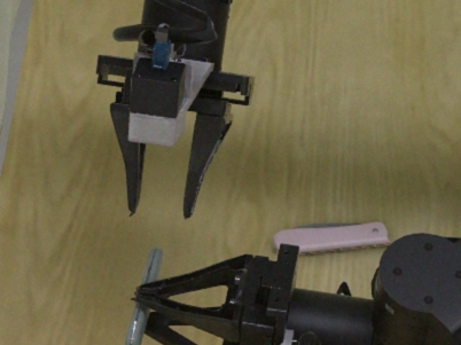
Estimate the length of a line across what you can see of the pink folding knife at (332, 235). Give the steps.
Real span ≈ 9.2 cm
Opposite edges: (273, 242), (387, 230)
Span in the image = √((387 - 273)² + (242 - 230)²) = 115 px
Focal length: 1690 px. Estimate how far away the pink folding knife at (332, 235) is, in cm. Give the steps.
Depth = focal length × real span / span in the image = 1690 × 9.2 / 115 = 135.2 cm
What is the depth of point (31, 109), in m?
1.39
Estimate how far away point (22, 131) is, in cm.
137.7
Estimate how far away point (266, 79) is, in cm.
142.0
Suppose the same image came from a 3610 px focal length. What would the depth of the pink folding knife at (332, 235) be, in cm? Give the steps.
Depth = focal length × real span / span in the image = 3610 × 9.2 / 115 = 288.8 cm
